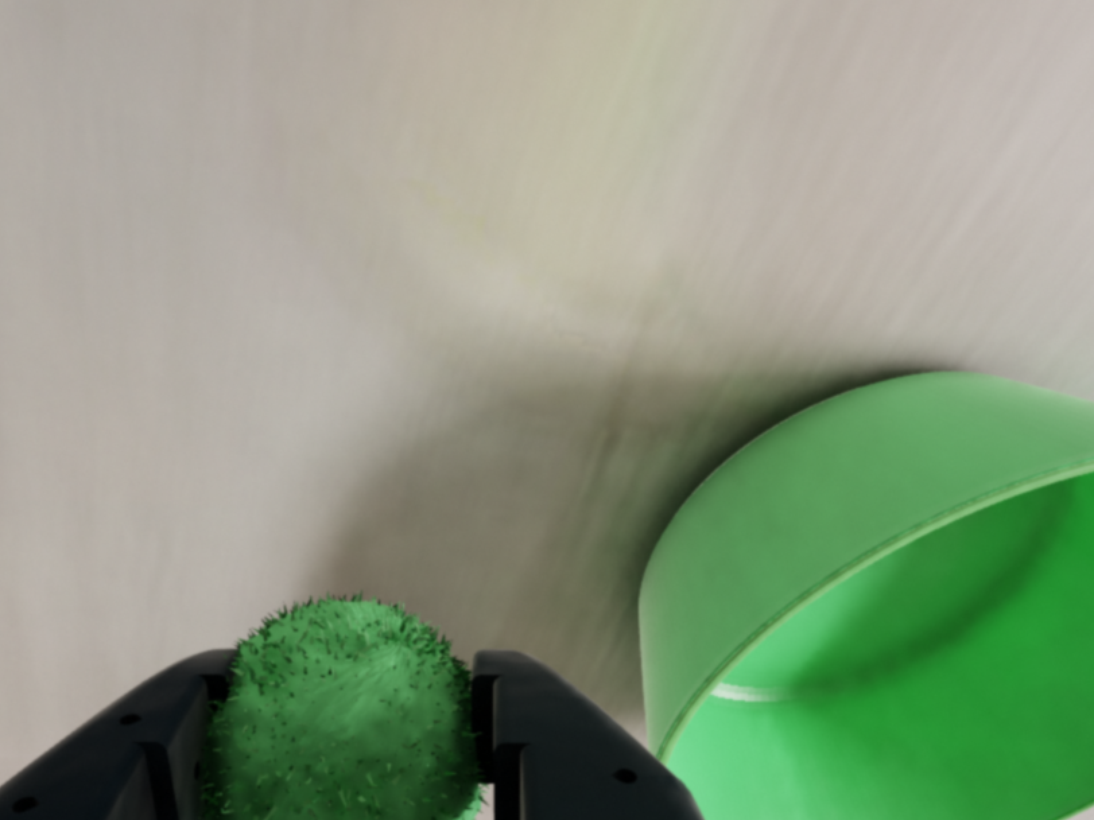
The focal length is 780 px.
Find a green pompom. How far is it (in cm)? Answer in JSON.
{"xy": [328, 710], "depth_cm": 6.3}
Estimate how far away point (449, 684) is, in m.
0.07
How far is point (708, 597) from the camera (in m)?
0.12
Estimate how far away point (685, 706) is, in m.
0.11
